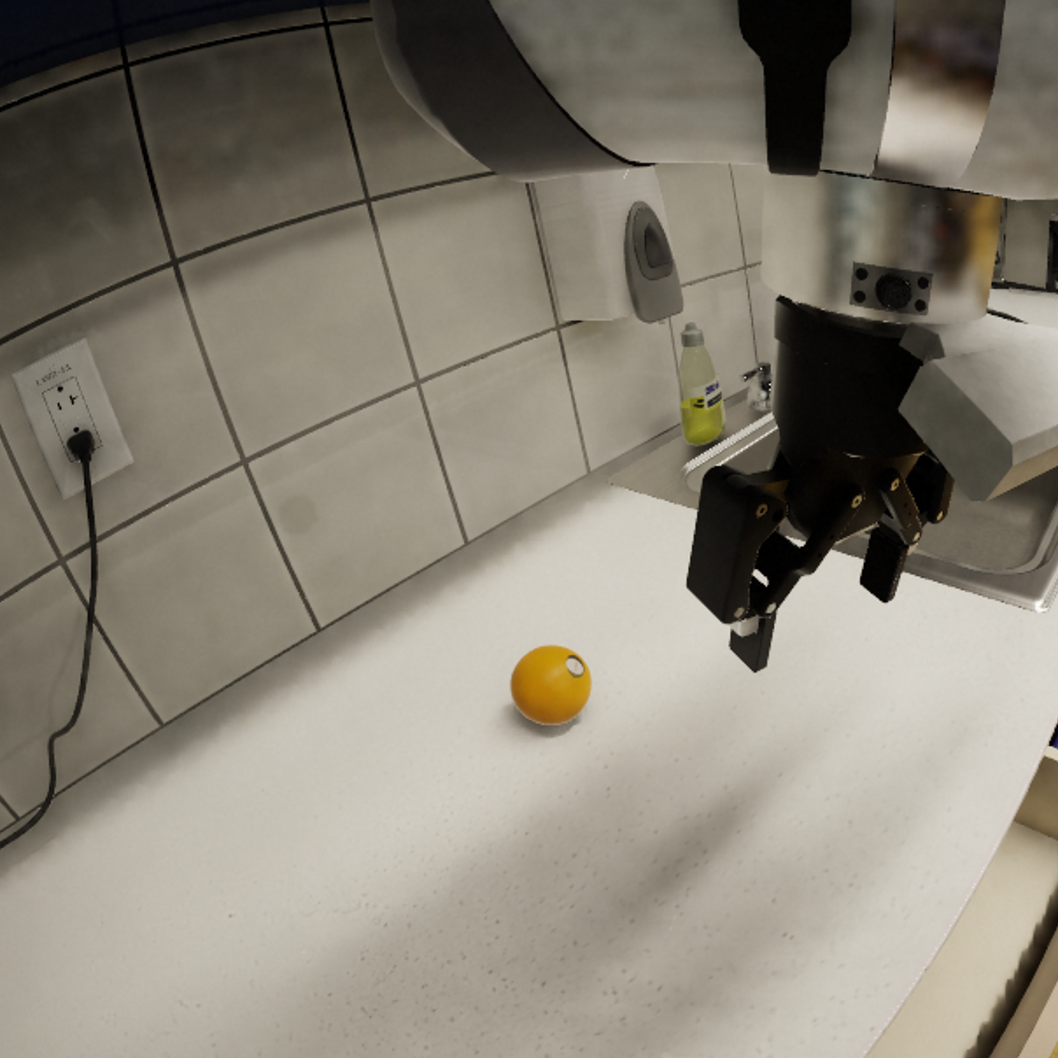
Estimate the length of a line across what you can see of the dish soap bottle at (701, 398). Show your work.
True size ≈ 13.1 cm
Edge pixels: (698, 346), (704, 444)
Apparent size = √((704 - 698)² + (444 - 346)²) = 98 px
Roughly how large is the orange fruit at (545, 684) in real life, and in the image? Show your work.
True size ≈ 6.1 cm
Edge pixels: (509, 684), (592, 684)
Apparent size = 592 - 509 = 83 px
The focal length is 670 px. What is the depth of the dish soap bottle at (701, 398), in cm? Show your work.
Distance from the camera = focal length × true size / apparent size = 670 × 13.1 / 98 = 89.6 cm
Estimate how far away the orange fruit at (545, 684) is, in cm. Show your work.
Distance from the camera = focal length × true size / apparent size = 670 × 6.1 / 83 = 49.2 cm
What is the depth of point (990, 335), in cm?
17.6
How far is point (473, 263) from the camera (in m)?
0.678
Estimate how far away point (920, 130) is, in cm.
9.5
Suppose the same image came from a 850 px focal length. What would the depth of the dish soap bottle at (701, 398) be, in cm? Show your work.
Distance from the camera = focal length × true size / apparent size = 850 × 13.1 / 98 = 113.6 cm
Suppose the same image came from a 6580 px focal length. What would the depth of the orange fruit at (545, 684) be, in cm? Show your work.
Distance from the camera = focal length × true size / apparent size = 6580 × 6.1 / 83 = 483.6 cm
